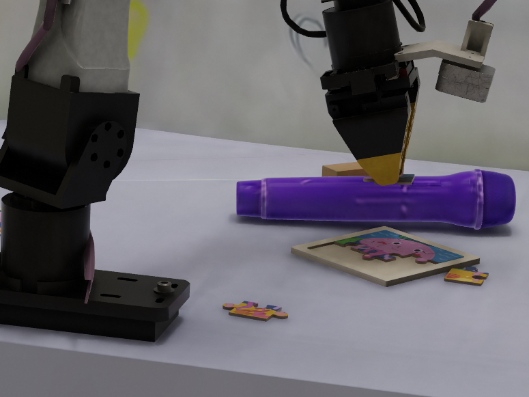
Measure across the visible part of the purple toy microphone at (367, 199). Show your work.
True size ≈ 23.5 cm
Edge pixels: (236, 199), (515, 199)
Size in pixels = 515 − 236 = 279 px
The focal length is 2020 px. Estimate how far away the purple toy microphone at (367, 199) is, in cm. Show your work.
Distance from the camera = focal length × true size ÷ size in pixels = 2020 × 23.5 ÷ 279 = 170.1 cm
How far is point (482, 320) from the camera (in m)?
1.486
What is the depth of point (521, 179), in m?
1.894
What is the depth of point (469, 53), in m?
1.592
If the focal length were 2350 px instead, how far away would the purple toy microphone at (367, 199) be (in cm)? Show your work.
Distance from the camera = focal length × true size ÷ size in pixels = 2350 × 23.5 ÷ 279 = 197.9 cm
